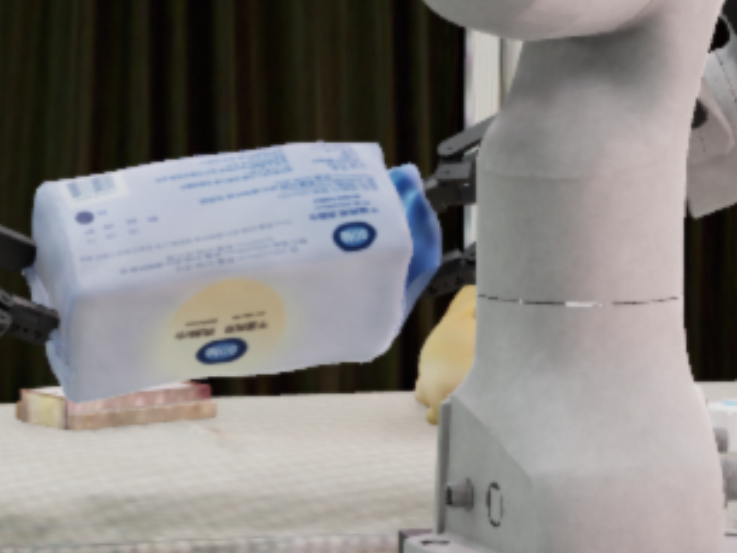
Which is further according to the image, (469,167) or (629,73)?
(469,167)

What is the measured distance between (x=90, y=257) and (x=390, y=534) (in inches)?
9.18

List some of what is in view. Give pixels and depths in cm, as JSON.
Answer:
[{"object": "tissue pack", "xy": [225, 230], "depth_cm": 296.3}]

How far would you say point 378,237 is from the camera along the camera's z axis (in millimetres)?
2967

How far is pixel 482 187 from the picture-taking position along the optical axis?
8.949 feet

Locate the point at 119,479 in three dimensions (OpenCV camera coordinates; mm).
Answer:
(-151, 123, 3125)

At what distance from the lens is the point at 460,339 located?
3304 millimetres

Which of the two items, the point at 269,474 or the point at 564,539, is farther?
the point at 269,474

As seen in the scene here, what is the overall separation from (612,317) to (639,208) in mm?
58

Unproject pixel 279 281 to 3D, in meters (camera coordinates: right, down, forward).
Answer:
(-0.051, 0.003, 2.955)

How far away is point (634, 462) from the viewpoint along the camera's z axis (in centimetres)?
264.4

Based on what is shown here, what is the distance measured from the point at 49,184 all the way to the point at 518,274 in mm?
394

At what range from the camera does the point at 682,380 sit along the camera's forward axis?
2.710 metres

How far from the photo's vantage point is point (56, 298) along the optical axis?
2.964m

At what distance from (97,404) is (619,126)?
28.58 inches

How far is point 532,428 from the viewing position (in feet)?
8.751

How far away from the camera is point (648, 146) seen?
270.1cm

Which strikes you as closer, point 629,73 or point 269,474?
point 629,73
